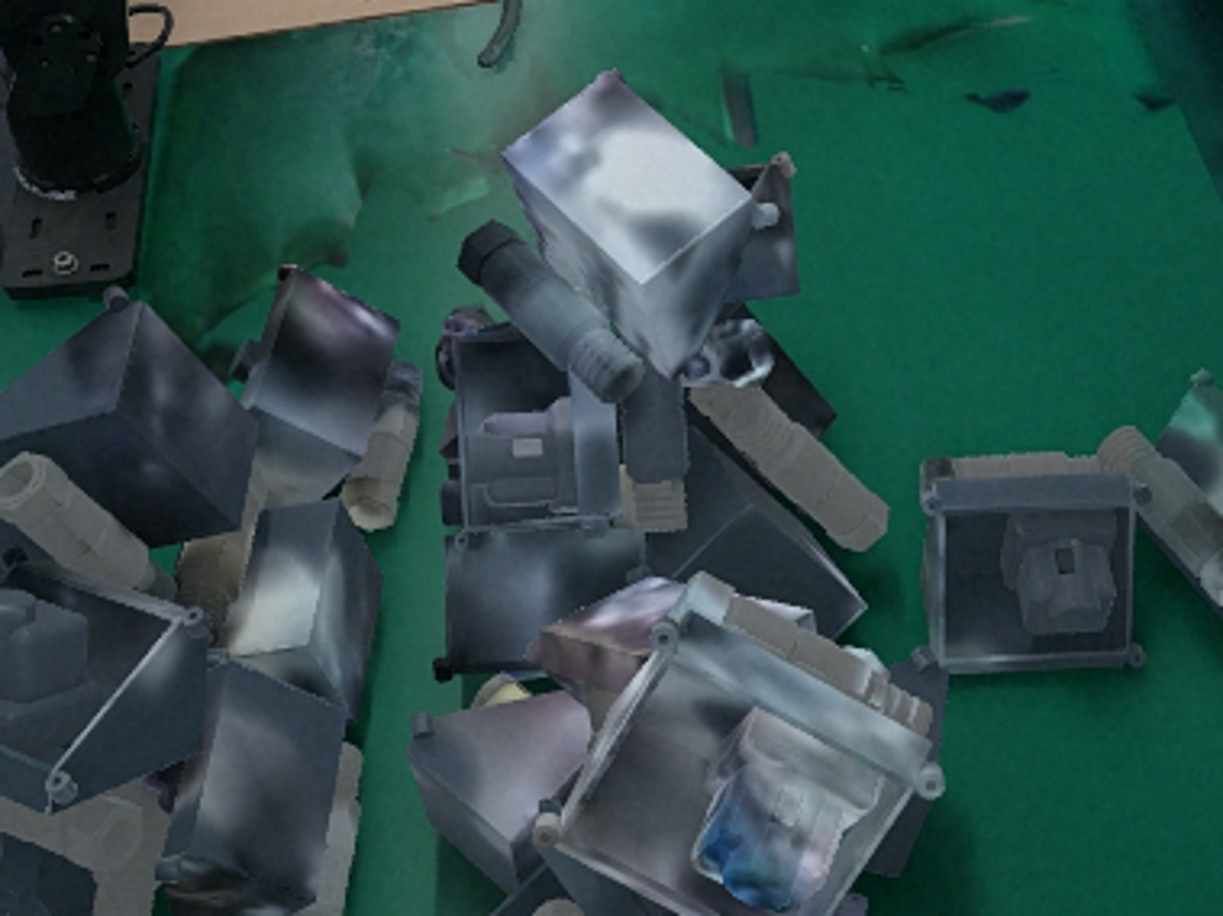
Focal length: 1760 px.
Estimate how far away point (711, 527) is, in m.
0.733
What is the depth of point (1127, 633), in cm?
78.4
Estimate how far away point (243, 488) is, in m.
0.736
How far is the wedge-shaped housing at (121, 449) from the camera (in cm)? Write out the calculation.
Real size ≈ 10.1 cm
Endpoints: (29, 536), (206, 369)
Size in the image = √((206 − 29)² + (536 − 369)²) = 243 px
Distance = focal length × real size ÷ size in the image = 1760 × 10.1 ÷ 243 = 73.2 cm
